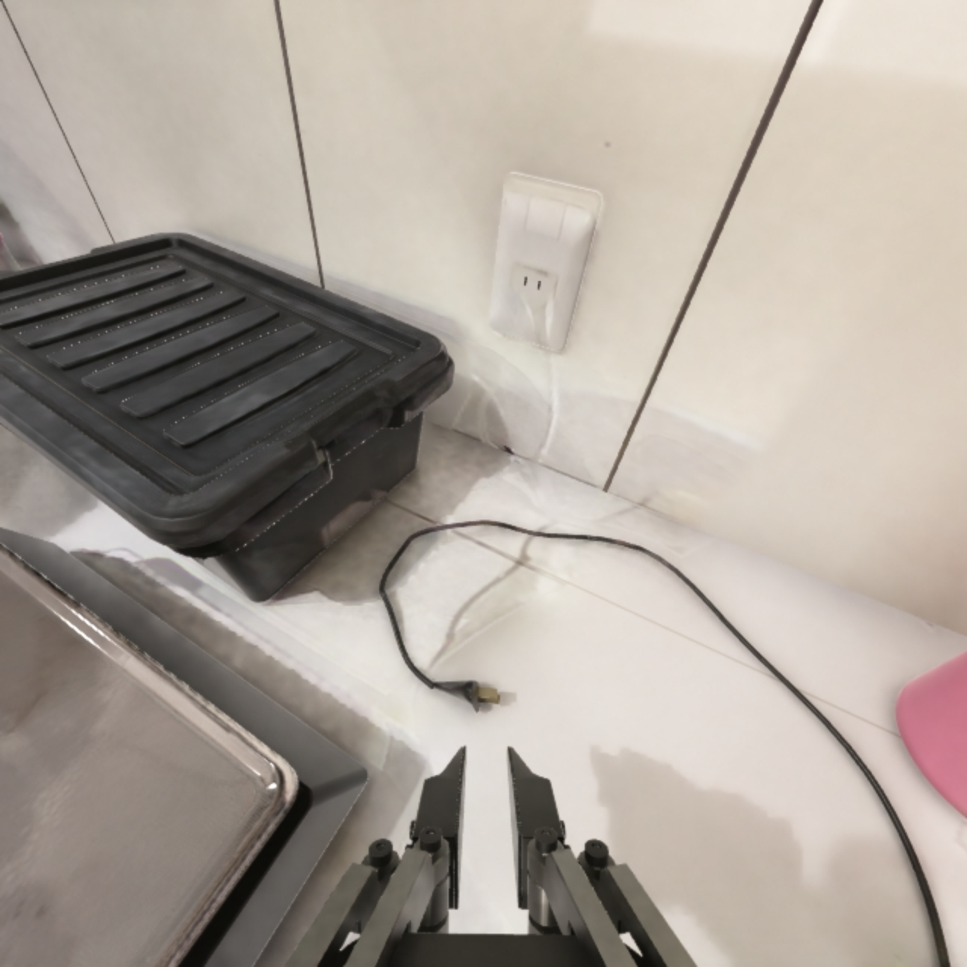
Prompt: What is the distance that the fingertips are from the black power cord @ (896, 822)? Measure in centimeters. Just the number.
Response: 32.7

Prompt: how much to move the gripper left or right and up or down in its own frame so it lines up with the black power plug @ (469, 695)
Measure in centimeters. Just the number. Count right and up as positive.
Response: [-1.1, -3.0]

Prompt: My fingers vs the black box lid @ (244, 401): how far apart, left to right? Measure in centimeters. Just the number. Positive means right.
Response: -18.0

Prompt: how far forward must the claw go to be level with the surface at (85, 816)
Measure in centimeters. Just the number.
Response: 0.7

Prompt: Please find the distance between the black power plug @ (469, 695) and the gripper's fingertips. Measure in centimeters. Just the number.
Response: 12.7

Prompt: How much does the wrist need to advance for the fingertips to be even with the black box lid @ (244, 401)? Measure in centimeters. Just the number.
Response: 13.6

